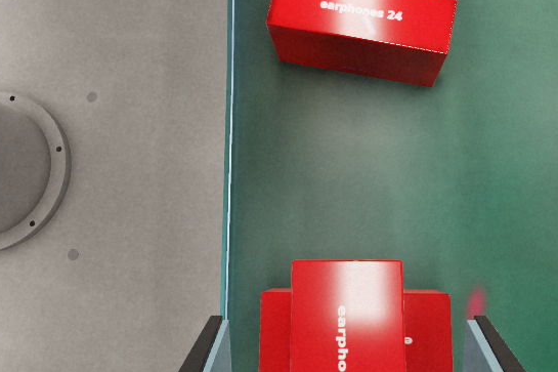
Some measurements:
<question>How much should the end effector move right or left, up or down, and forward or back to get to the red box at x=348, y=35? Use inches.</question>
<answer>right 0.2 inches / up 4.5 inches / forward 7.1 inches</answer>
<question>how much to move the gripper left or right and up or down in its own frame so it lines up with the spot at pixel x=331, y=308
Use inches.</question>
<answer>left 0.2 inches / down 1.5 inches</answer>
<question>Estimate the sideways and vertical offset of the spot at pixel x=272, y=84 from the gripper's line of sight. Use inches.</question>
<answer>left 2.0 inches / up 3.0 inches</answer>
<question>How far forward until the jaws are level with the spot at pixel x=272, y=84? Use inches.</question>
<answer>9.4 inches</answer>
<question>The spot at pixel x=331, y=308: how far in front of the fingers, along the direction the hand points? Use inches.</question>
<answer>3.7 inches</answer>
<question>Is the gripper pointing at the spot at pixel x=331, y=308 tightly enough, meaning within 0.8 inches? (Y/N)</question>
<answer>N</answer>
